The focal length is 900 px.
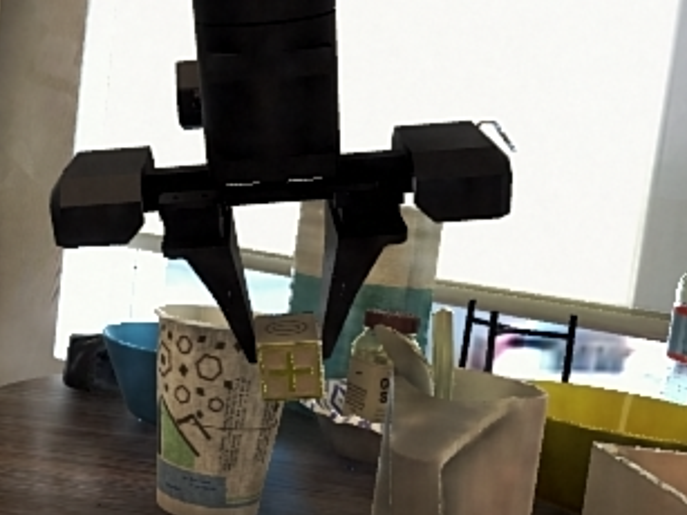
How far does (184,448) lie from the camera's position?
0.490m

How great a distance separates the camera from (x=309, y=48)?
342 mm

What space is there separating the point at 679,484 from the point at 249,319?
323mm

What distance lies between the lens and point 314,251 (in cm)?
80.0

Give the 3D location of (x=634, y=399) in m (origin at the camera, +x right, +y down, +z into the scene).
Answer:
(0.221, 0.111, 0.747)

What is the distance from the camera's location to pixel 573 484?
616 millimetres

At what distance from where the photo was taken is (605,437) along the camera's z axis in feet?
1.942

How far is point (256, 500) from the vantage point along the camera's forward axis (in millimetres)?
513

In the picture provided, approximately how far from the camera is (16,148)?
200.0 cm

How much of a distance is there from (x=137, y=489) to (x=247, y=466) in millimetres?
85

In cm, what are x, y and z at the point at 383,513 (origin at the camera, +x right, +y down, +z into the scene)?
(1.9, 13.1, 46.9)

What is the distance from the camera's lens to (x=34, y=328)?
76.53 inches

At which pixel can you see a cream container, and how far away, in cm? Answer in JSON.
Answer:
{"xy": [464, 455], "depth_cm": 44.7}

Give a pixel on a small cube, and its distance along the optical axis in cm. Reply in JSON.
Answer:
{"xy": [296, 379], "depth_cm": 40.7}
